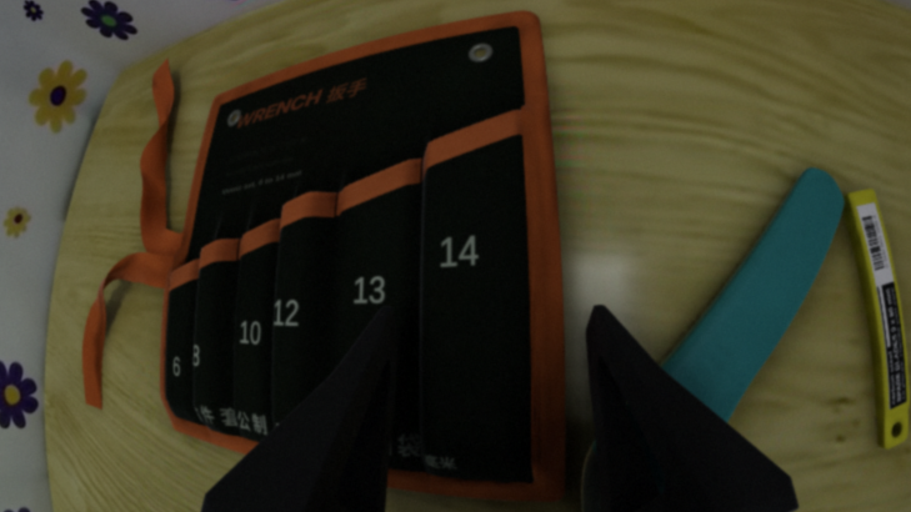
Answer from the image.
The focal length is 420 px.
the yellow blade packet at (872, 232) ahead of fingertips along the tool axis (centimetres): 0.6
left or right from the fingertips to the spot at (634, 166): right
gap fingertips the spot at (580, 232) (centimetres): 4.8
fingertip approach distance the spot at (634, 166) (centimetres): 5.2
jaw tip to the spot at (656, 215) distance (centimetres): 7.1
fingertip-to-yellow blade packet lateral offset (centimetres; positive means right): +14.7
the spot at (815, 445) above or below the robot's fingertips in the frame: below
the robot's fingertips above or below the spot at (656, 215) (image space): below
